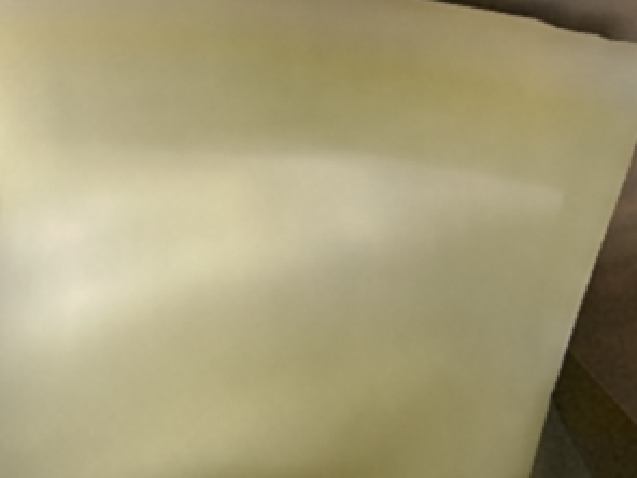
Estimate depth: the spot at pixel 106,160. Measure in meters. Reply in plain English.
Looking through the camera, the spot at pixel 106,160 is about 0.092 meters away.
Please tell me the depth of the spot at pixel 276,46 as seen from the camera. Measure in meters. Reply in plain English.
The spot at pixel 276,46 lies at roughly 0.090 meters from the camera.
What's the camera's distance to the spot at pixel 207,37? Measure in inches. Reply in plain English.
The spot at pixel 207,37 sits 3.5 inches from the camera.
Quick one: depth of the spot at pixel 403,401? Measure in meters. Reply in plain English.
The spot at pixel 403,401 lies at roughly 0.099 meters from the camera.
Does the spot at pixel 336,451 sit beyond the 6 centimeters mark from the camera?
Yes.
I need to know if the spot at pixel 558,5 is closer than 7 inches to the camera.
Yes.
